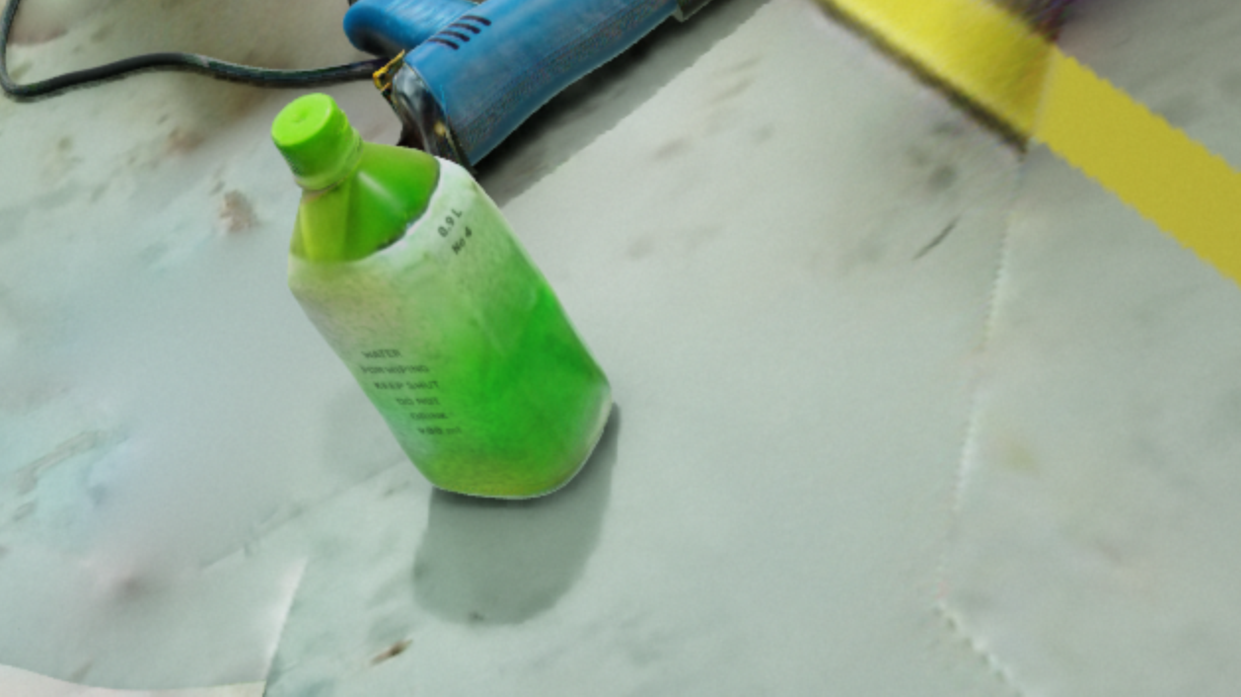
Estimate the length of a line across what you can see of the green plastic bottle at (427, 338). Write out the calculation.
True size ≈ 9.6 cm
Endpoints: (361, 387), (534, 262)
Size in pixels = sqrt((534 - 361)^2 + (387 - 262)^2) = 213 px
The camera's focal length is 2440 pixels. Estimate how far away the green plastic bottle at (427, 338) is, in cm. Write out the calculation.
Distance from the camera = focal length * true size / size in pixels = 2440 * 9.6 / 213 = 110.0 cm
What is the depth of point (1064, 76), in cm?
113.8
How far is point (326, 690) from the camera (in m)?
1.086
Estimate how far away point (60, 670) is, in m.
1.180
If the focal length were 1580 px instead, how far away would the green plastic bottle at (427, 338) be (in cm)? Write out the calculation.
Distance from the camera = focal length * true size / size in pixels = 1580 * 9.6 / 213 = 71.2 cm
